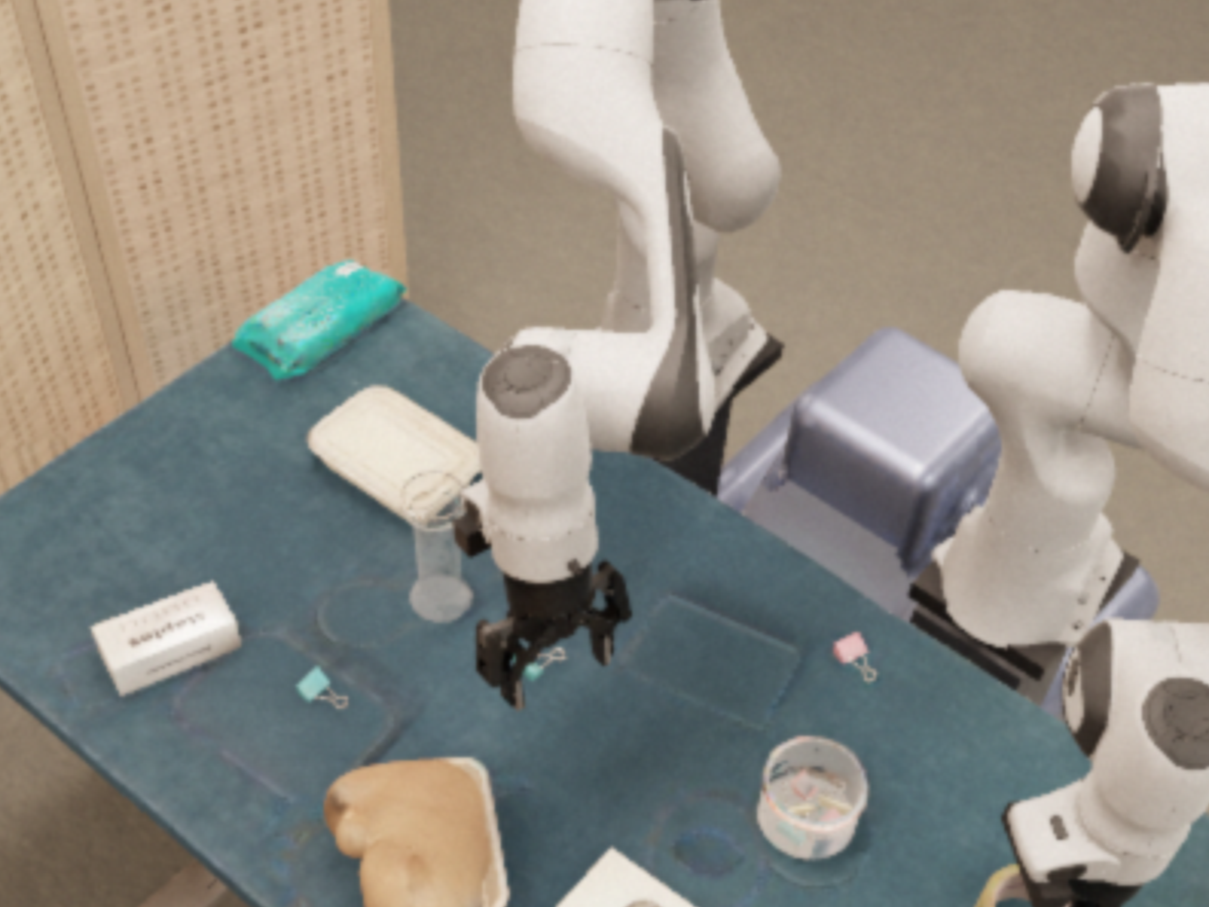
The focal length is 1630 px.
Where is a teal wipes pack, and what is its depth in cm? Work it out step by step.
Pixel: (288, 319)
Opposite edges: (255, 360), (383, 274)
Size in the image = sqrt((383 - 255)**2 + (360 - 274)**2) = 154 px
True size ~ 18.8 cm
Distance = focal length * true size / size in the image = 1630 * 18.8 / 154 = 199.0 cm
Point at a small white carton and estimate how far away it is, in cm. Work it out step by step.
Pixel: (154, 642)
Opposite edges: (104, 662), (229, 610)
Size in the image = sqrt((229 - 104)**2 + (662 - 610)**2) = 135 px
True size ~ 13.5 cm
Distance = focal length * true size / size in the image = 1630 * 13.5 / 135 = 163.0 cm
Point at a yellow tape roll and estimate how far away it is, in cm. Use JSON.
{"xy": [1002, 884], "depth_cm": 153.3}
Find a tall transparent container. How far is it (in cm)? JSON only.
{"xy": [428, 493], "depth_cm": 165.1}
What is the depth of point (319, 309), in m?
1.931
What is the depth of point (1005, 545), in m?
1.644
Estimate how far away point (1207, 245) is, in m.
1.111
